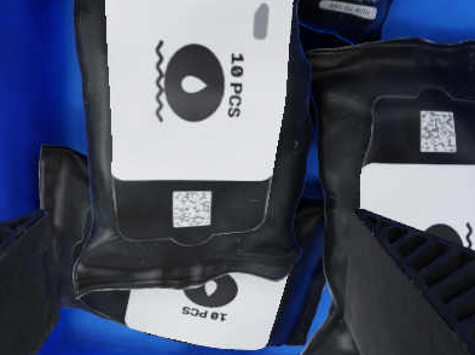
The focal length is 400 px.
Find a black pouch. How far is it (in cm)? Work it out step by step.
Pixel: (208, 121)
Edge pixels: (81, 81), (311, 72)
Apparent size = √((311 − 81)² + (81 − 72)²) = 230 px
Real size ≈ 7.2 cm
Distance = focal length × real size / apparent size = 400 × 7.2 / 230 = 12.5 cm
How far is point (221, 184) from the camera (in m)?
0.13
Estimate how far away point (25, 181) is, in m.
0.16
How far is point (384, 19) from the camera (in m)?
0.16
